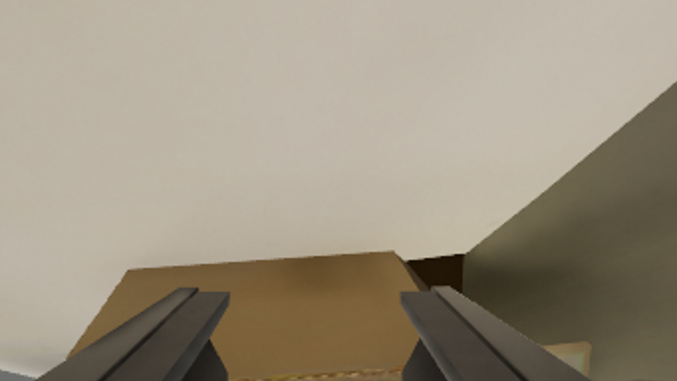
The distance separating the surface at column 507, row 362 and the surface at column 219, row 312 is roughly 5.6 cm.
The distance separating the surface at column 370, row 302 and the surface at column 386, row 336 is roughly 2.3 cm.
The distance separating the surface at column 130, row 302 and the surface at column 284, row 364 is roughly 7.8 cm.
